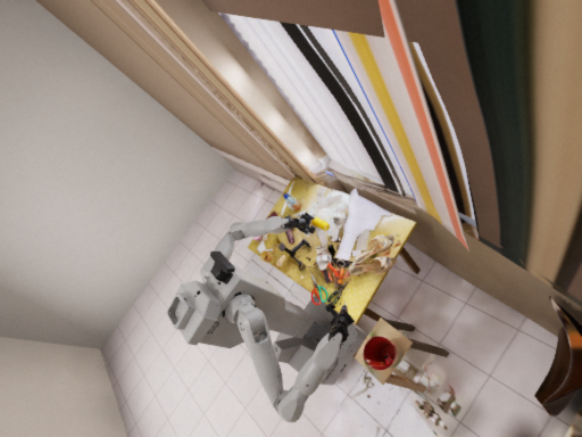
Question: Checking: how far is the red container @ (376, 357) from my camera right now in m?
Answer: About 1.92 m from the camera.

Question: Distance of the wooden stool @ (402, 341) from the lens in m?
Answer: Its depth is about 1.91 m.

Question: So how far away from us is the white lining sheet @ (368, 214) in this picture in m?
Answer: That's 2.06 m.

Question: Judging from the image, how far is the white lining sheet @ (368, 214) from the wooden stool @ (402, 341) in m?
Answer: Best guess: 0.79 m.

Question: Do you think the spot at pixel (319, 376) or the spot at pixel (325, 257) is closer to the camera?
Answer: The spot at pixel (319, 376) is in front.

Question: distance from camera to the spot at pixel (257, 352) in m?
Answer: The camera is 1.51 m from the spot at pixel (257, 352).

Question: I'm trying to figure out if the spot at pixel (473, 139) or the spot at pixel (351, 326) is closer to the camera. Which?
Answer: The spot at pixel (473, 139) is closest.

